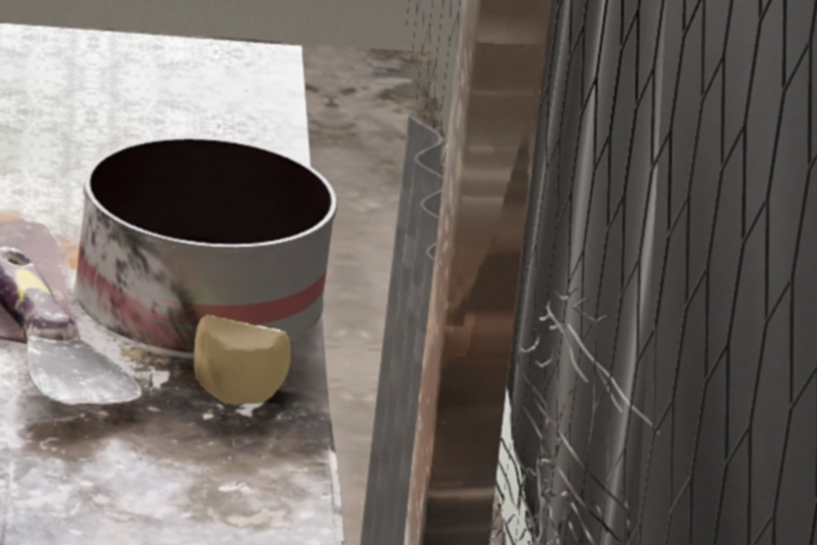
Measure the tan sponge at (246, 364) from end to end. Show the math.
Actual span ≈ 6.1 cm
Edges: (194, 354), (286, 373)
Apparent span = sqrt((286 - 194)^2 + (373 - 354)^2) = 94 px
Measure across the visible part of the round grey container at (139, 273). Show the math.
Actual span ≈ 16.5 cm
Edges: (80, 234), (328, 257)
Apparent span = sqrt((328 - 80)^2 + (257 - 234)^2) = 249 px
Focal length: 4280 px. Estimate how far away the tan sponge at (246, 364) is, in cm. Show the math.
Distance from the camera = focal length * actual span / apparent span = 4280 * 6.1 / 94 = 277.7 cm
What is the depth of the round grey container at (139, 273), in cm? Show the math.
Distance from the camera = focal length * actual span / apparent span = 4280 * 16.5 / 249 = 283.6 cm
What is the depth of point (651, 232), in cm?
379.0
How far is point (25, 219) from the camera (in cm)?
296.7
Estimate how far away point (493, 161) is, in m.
2.118
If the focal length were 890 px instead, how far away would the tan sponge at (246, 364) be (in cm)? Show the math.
Distance from the camera = focal length * actual span / apparent span = 890 * 6.1 / 94 = 57.8 cm
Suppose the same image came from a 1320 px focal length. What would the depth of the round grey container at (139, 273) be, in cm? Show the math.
Distance from the camera = focal length * actual span / apparent span = 1320 * 16.5 / 249 = 87.5 cm
